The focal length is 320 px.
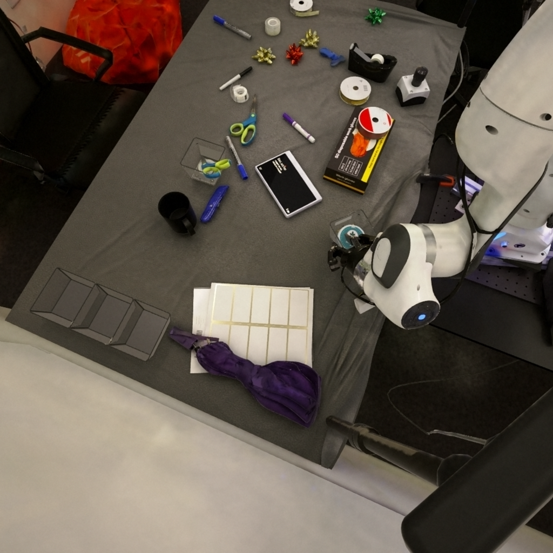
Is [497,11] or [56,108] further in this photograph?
[497,11]

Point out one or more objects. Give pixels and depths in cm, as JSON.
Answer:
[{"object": "black box", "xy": [358, 169], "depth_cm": 92.9}, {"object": "clear plastic tray", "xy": [74, 296], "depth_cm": 87.6}, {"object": "red white ribbon spool", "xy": [377, 130], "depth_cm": 93.5}]

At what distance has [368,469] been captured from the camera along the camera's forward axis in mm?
987

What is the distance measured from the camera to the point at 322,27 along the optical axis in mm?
1170

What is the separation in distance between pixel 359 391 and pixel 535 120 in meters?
0.663

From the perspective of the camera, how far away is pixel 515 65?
0.324m

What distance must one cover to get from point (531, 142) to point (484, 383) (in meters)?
1.492

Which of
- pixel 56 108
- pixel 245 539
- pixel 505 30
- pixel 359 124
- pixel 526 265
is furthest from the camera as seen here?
pixel 505 30

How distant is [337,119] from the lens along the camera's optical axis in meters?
1.052

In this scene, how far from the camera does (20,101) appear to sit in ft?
4.457

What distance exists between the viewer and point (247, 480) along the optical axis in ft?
1.497

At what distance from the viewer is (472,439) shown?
1.202 feet

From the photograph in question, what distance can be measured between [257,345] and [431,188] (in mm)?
695

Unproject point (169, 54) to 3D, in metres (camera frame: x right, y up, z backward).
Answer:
(-0.621, 1.291, -1.888)

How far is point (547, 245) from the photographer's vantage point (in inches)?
31.24

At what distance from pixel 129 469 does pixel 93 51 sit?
1559 mm

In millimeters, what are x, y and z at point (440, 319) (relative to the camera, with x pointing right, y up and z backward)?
(436, -116, -862)

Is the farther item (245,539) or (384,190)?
(384,190)
